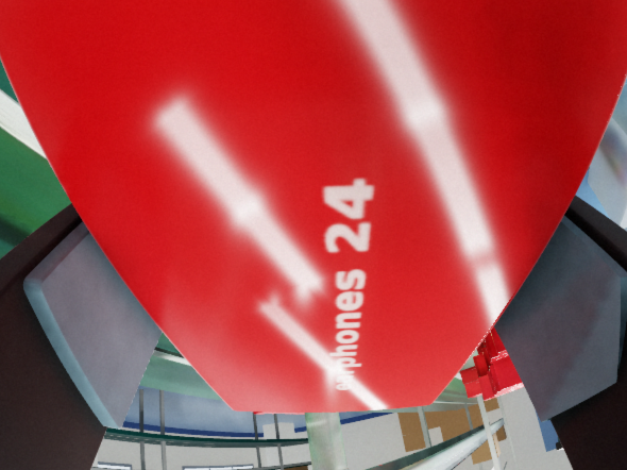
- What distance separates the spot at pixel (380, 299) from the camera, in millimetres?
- Maybe 54 mm.
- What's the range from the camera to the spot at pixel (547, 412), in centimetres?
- 4 cm from the camera.
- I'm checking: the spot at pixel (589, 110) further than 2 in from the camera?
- no
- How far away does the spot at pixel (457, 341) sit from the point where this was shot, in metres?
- Maybe 0.07 m.
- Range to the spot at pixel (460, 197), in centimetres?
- I'd say 4 cm.
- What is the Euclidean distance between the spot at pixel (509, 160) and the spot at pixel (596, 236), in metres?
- ~0.02 m
